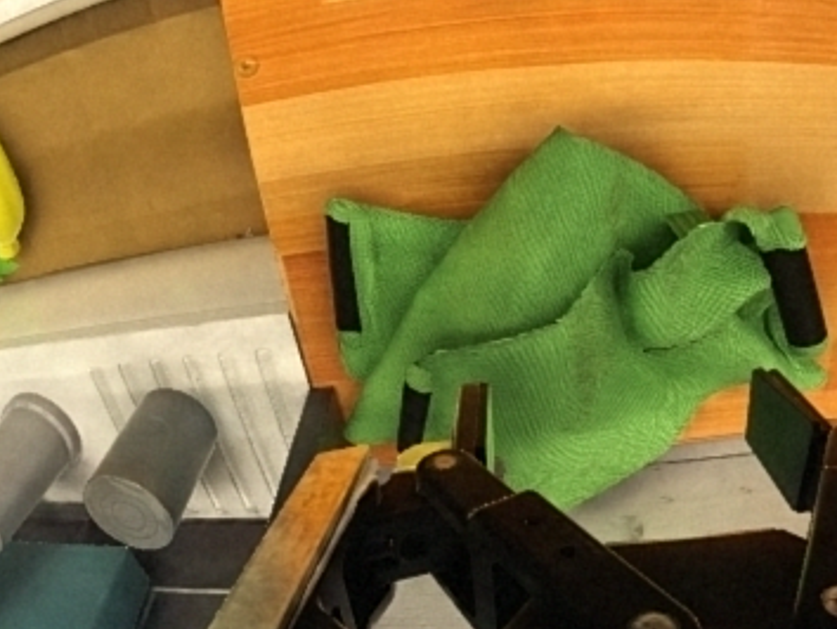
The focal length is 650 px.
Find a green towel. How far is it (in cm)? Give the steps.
Position in the image: (620, 282)
Opposite edges: (362, 382), (806, 239)
Apparent size = √((806 − 362)² + (382 − 239)²) = 466 px
Real size ≈ 17.6 cm
Depth = focal length × real size / apparent size = 650 × 17.6 / 466 = 24.5 cm
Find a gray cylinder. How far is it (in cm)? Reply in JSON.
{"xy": [140, 502], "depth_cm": 22.6}
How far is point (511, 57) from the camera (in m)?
0.201
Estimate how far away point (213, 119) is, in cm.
29.2
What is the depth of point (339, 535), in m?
0.098
